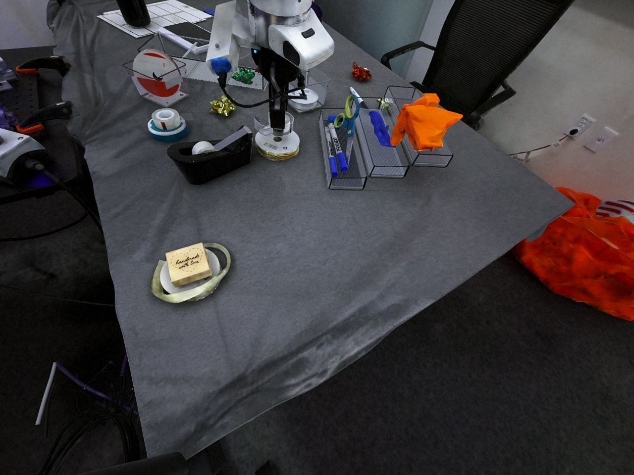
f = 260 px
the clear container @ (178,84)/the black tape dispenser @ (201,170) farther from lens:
The clear container.
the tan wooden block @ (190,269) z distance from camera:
36 cm.
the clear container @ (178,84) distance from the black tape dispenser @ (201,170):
31 cm.
